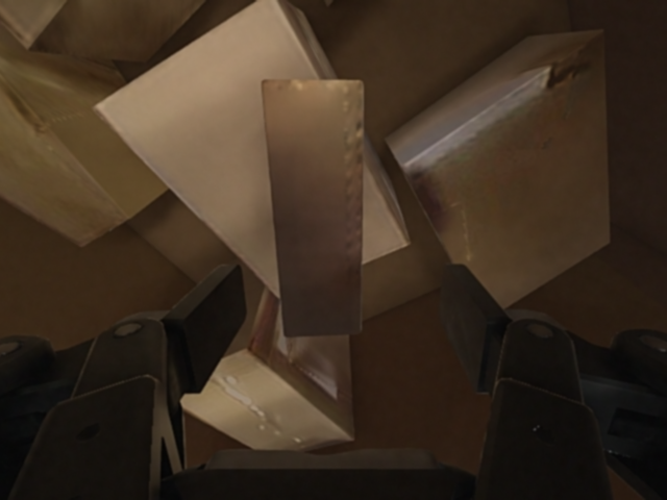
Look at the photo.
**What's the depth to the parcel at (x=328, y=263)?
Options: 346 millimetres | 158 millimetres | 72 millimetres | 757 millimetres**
158 millimetres

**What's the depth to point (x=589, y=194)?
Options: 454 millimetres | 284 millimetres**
284 millimetres

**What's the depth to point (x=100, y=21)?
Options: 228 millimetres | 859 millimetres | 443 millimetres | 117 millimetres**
228 millimetres

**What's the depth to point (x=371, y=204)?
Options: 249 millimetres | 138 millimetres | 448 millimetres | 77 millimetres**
249 millimetres

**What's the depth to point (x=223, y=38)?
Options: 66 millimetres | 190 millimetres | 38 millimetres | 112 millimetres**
190 millimetres

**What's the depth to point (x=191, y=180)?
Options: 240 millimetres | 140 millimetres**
240 millimetres

